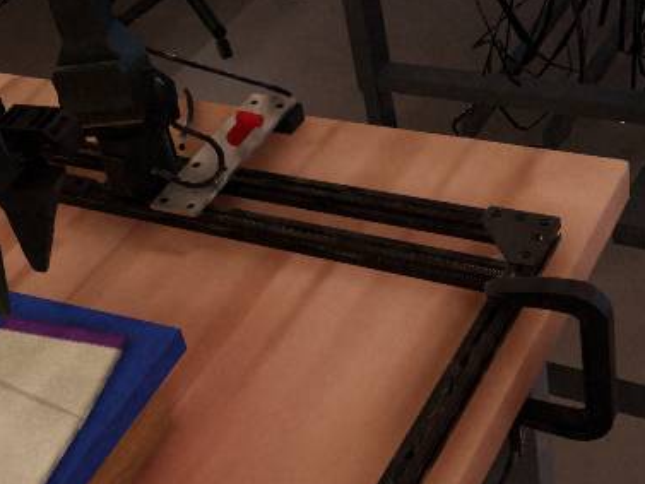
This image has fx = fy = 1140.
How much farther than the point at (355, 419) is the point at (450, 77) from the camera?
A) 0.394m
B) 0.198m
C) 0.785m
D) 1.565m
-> D
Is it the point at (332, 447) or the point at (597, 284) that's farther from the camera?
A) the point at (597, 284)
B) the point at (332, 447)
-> A
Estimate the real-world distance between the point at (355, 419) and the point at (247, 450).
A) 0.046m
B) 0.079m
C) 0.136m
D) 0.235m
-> B
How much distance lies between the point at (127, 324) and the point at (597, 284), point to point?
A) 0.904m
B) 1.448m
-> B
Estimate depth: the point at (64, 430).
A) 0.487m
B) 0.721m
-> B
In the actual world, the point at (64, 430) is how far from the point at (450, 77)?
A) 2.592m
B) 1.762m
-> B
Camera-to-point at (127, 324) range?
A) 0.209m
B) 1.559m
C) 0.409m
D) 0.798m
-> D
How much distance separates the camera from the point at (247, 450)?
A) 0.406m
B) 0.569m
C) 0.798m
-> C
